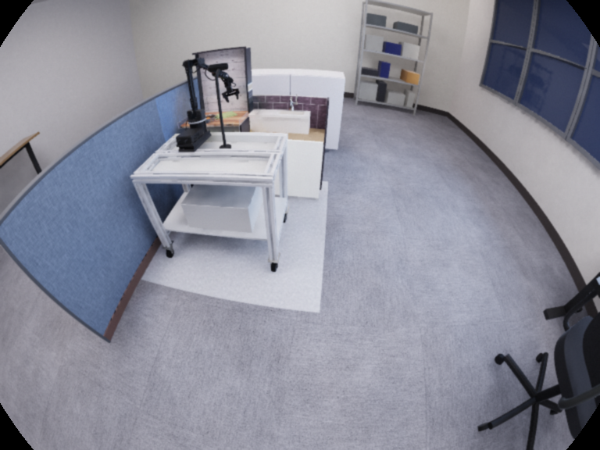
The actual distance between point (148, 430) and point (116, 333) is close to fifty-one centimetres.
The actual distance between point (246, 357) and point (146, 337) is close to fifty-one centimetres.
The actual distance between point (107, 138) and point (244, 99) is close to eighty-seven centimetres.
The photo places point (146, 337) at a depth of ninety centimetres.
